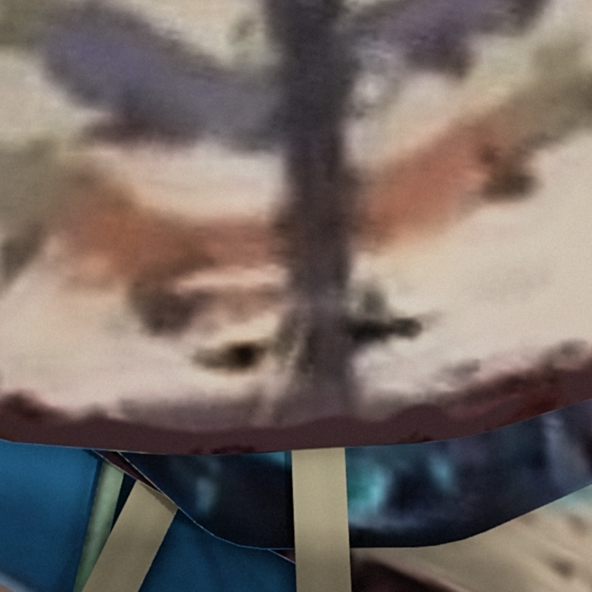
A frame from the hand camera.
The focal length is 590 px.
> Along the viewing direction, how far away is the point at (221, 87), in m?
Looks like 0.097 m.
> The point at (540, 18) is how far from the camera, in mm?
The depth is 100 mm.
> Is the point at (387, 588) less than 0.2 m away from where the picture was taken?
yes
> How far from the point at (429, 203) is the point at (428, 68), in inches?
Best guess: 0.9 in.
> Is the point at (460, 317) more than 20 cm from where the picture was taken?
no
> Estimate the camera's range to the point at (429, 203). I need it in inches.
Roughly 3.8 in.
